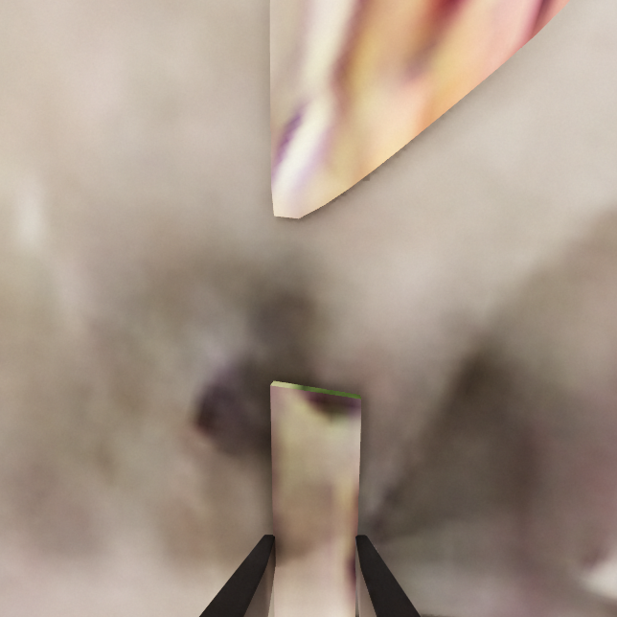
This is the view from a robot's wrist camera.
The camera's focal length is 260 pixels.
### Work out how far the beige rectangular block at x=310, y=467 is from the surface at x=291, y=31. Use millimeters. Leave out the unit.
132

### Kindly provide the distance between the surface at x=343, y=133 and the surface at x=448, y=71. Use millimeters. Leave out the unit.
27

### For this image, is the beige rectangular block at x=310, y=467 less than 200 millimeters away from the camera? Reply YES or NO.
YES

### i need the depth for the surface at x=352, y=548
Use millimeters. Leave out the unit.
82

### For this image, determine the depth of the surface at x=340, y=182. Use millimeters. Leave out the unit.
80

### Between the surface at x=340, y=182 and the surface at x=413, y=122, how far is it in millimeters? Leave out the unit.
23

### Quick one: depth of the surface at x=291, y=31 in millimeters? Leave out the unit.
82

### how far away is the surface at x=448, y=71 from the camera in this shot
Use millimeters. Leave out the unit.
64

